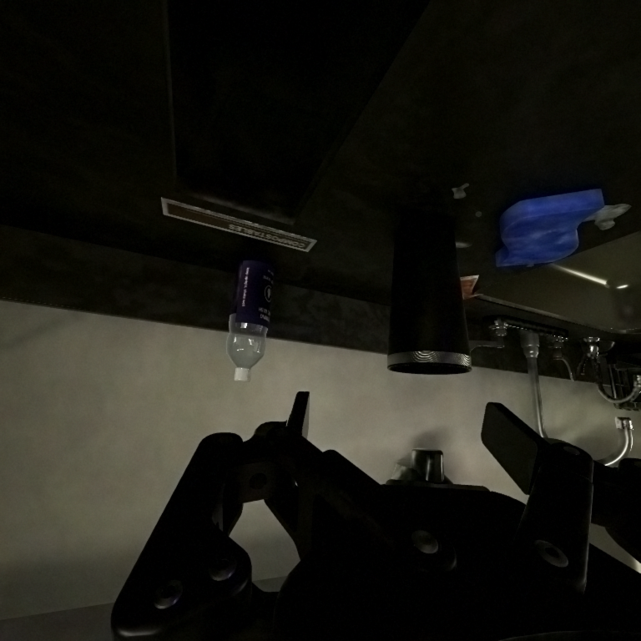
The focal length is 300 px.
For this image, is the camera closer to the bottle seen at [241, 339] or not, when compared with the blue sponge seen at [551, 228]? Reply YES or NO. NO.
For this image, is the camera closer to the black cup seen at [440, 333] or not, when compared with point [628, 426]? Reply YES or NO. YES.
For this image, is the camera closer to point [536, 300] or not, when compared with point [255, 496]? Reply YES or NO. NO.
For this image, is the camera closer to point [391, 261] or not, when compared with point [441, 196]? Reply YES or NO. NO.
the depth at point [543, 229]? Approximately 30.6 centimeters.
